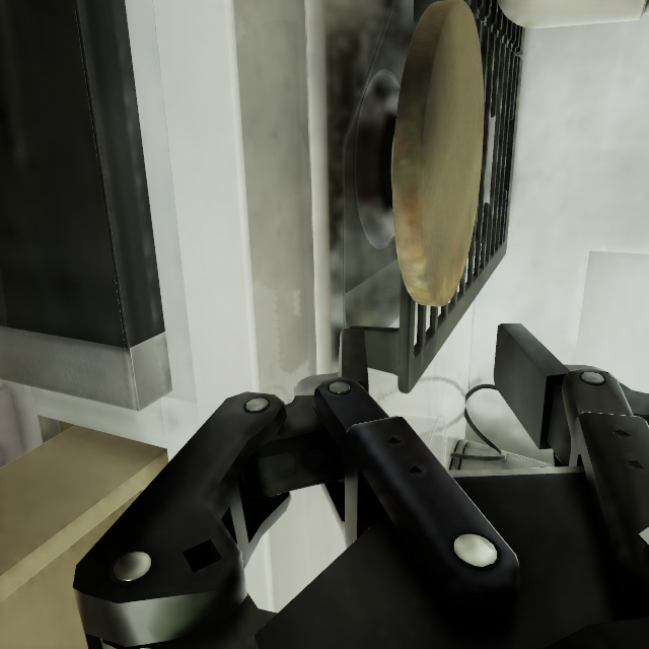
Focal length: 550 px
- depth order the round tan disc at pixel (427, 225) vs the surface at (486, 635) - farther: the round tan disc at pixel (427, 225)
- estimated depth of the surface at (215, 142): 235 mm
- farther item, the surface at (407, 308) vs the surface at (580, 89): the surface at (580, 89)
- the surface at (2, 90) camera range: 286 mm
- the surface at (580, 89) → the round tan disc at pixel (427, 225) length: 560 mm
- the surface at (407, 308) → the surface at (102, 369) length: 183 mm
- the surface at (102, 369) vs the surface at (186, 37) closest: the surface at (186, 37)
